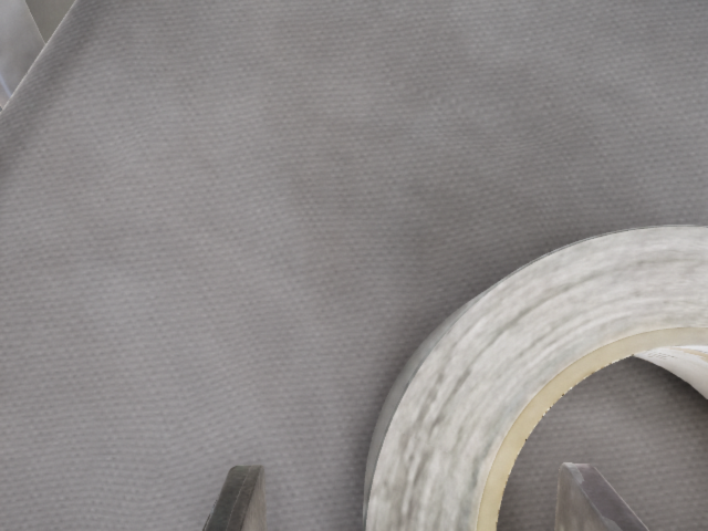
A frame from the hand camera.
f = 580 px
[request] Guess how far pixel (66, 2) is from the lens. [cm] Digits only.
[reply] 91.6
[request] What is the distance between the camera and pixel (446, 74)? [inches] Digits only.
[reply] 6.7
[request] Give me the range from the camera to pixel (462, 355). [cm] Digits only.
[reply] 10.7
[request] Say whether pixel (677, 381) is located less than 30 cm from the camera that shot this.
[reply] Yes.
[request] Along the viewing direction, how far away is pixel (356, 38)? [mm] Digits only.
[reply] 171
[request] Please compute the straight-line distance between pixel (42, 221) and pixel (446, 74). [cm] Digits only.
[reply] 12.0
